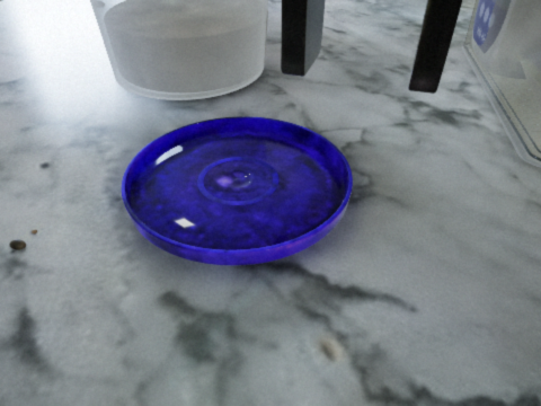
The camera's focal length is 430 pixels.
**Give me the depth of the blue round lid near <188, 182>.**
About 16.5 centimetres

**Quick one: the spot at pixel <402, 320> or the spot at pixel <488, 164>, which is farther out from the camera?**
The spot at pixel <488, 164>

**Along the optical axis, what's the offset from the spot at pixel <357, 279> to the spot at pixel <122, 171>?**
About 4.3 centimetres

**Could you figure out which of the spot at pixel <360, 276> and the spot at pixel <290, 20> is farther away?**
The spot at pixel <360, 276>

